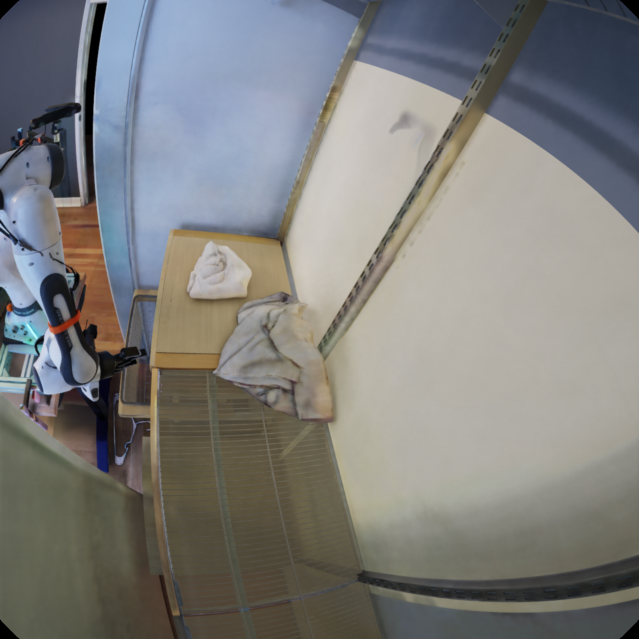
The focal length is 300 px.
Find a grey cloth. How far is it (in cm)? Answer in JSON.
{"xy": [261, 336], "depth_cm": 78.1}
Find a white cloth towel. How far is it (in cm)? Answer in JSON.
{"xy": [209, 268], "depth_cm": 89.1}
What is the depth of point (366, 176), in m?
0.65
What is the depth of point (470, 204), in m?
0.38
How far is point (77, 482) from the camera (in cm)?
46.2
